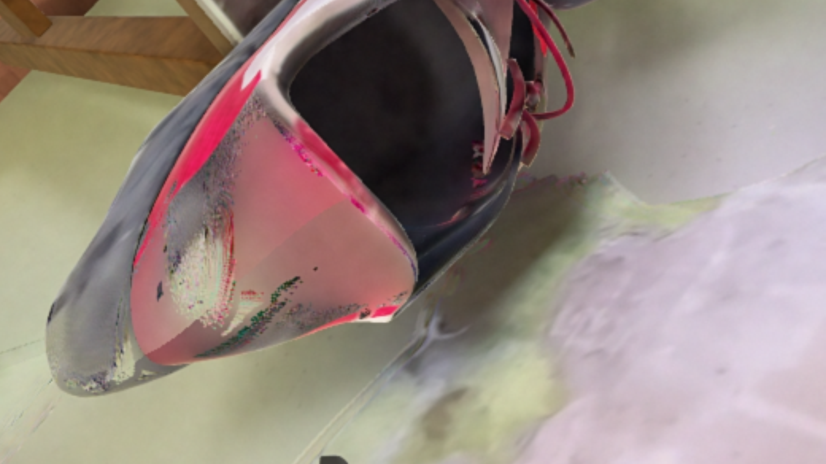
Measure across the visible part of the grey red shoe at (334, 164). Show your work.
True size ≈ 11.9 cm
Edge pixels: (220, 62), (449, 267)
Size in the image = √((449 − 220)² + (267 − 62)²) = 307 px
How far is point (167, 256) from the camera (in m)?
0.281
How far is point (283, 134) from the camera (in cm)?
24.7
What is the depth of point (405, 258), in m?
0.261
